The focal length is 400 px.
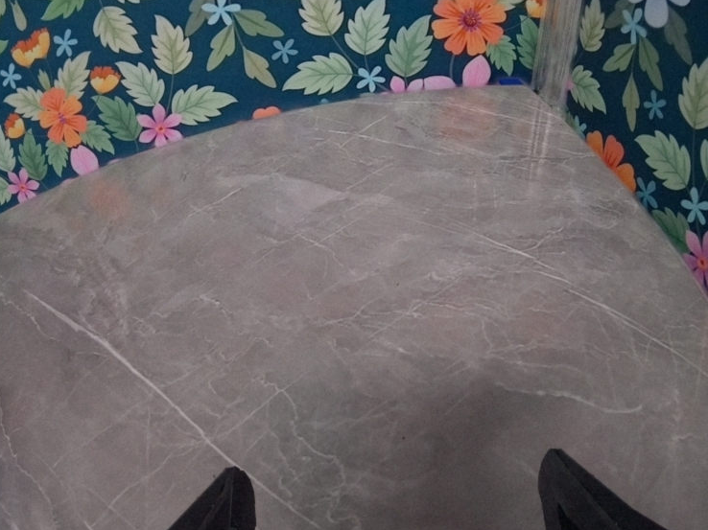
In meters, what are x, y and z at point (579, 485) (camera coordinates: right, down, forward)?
(0.048, 0.048, 0.066)

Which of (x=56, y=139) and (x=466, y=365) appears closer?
(x=466, y=365)

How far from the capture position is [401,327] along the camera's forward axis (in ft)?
0.705

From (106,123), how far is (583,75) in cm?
56.7

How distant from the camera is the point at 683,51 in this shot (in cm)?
21.6

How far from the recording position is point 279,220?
285 millimetres

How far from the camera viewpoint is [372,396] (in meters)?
0.191

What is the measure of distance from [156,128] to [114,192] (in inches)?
4.30

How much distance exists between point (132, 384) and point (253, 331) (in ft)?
0.286

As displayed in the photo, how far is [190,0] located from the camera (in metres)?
0.326

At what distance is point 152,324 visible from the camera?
240 millimetres

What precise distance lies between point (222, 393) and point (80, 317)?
0.152 metres

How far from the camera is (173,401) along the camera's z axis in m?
0.203

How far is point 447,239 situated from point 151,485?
23.2 cm

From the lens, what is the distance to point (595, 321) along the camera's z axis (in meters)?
0.198

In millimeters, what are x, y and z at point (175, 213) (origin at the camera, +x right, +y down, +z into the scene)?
(-153, -46, 314)

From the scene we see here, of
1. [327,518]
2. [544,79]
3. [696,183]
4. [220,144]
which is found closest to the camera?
[327,518]

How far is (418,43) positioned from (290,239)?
286 mm

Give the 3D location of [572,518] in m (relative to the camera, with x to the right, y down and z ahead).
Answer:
(0.047, 0.056, 0.065)

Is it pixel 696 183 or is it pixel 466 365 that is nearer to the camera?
pixel 466 365

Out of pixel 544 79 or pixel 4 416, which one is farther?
pixel 544 79

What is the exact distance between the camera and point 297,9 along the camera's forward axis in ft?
1.160

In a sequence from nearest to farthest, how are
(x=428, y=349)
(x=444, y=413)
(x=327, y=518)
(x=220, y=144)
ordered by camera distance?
(x=327, y=518) → (x=444, y=413) → (x=428, y=349) → (x=220, y=144)
